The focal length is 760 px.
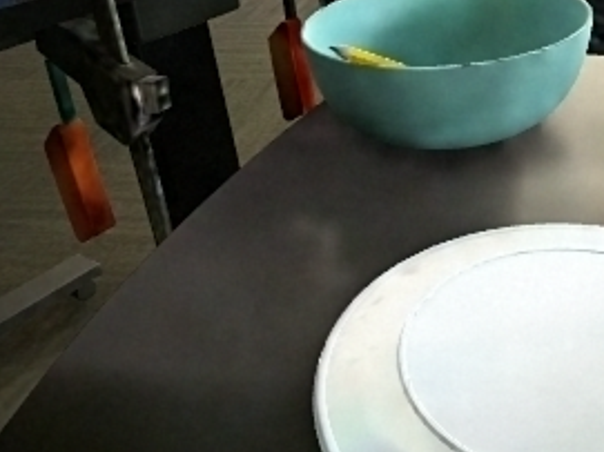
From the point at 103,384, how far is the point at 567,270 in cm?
19.1

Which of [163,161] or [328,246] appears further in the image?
[163,161]

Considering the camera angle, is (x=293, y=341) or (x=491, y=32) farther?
(x=491, y=32)

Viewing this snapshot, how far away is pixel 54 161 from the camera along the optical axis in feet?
1.668

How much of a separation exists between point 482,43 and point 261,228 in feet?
0.737

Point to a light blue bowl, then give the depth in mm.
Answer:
(482, 76), 368 mm

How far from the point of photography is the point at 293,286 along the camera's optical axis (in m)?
0.345

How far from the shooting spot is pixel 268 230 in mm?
389

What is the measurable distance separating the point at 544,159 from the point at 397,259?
12.1 centimetres

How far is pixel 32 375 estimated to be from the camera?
1421 mm

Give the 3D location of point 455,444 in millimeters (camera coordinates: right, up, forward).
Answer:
(49, -69, 238)

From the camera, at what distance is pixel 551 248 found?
0.318 metres

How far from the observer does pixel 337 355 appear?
0.965 feet

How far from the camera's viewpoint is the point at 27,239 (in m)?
1.844

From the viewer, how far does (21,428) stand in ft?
0.971

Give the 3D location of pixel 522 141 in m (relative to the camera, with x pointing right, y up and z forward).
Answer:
(0.129, 0.049, 0.431)

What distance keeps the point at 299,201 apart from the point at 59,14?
0.156 m

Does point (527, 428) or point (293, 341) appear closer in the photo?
point (527, 428)
